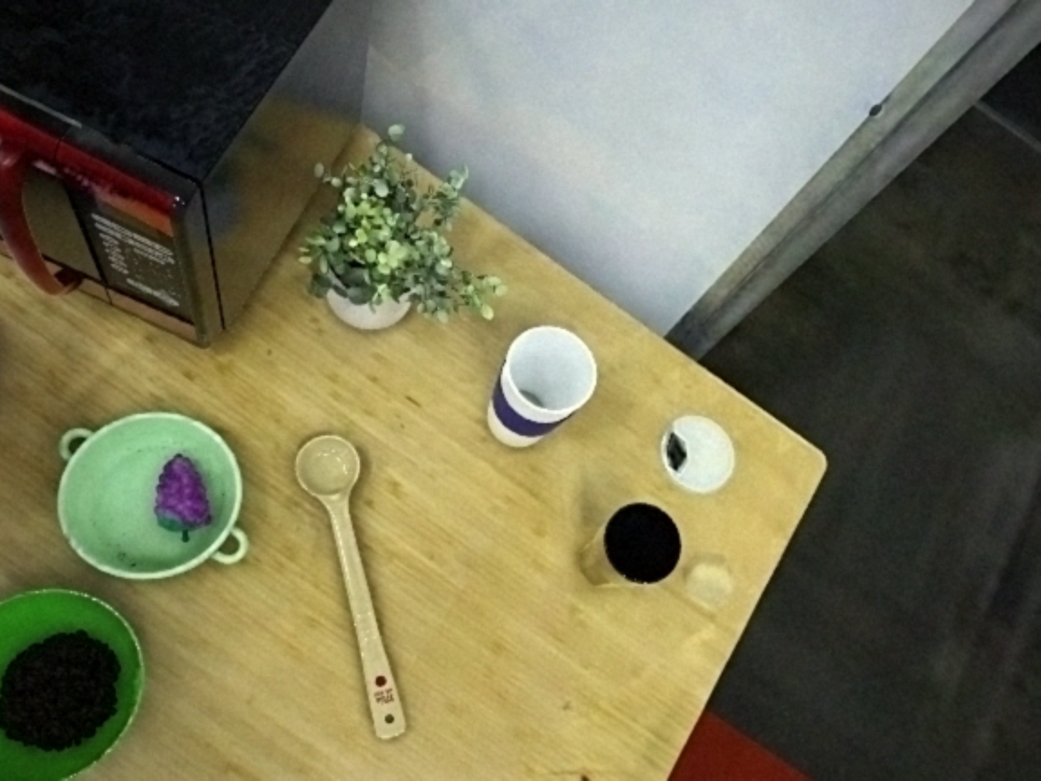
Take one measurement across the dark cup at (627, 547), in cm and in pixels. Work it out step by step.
Real span: about 7.7 cm
Edge pixels: (604, 524), (660, 580)
Span in the image = sqrt((660 - 604)^2 + (580 - 524)^2) = 79 px
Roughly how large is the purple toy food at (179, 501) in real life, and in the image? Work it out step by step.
Real span: about 7.1 cm
Edge pixels: (167, 462), (189, 531)
Span in the image = sqrt((189 - 167)^2 + (531 - 462)^2) = 72 px
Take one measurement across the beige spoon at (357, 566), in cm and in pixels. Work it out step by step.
Real span: about 28.1 cm
Edge pixels: (318, 437), (402, 710)
Span in the image = sqrt((402 - 318)^2 + (710 - 437)^2) = 286 px
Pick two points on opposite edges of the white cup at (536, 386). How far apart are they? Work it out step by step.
Real span: about 8.6 cm
Edge pixels: (500, 369), (578, 407)
Span in the image = sqrt((578 - 500)^2 + (407 - 369)^2) = 87 px
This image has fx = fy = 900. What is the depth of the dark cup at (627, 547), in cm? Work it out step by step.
Distance = focal length * real span / span in the image = 900 * 7.7 / 79 = 87.7 cm
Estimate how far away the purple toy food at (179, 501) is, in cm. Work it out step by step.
Distance = focal length * real span / span in the image = 900 * 7.1 / 72 = 88.8 cm
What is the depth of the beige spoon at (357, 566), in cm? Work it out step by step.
Distance = focal length * real span / span in the image = 900 * 28.1 / 286 = 88.4 cm
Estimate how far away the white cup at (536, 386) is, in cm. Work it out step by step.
Distance = focal length * real span / span in the image = 900 * 8.6 / 87 = 89.0 cm
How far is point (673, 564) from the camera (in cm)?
85.0
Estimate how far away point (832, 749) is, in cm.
181.4
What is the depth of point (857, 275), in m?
2.22
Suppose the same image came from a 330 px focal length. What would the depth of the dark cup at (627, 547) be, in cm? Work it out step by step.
Distance = focal length * real span / span in the image = 330 * 7.7 / 79 = 32.2 cm
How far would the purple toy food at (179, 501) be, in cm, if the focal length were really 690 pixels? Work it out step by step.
Distance = focal length * real span / span in the image = 690 * 7.1 / 72 = 68.0 cm
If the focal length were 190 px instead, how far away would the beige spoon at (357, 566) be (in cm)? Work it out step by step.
Distance = focal length * real span / span in the image = 190 * 28.1 / 286 = 18.7 cm
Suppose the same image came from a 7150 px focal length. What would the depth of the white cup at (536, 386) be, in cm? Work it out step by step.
Distance = focal length * real span / span in the image = 7150 * 8.6 / 87 = 706.8 cm
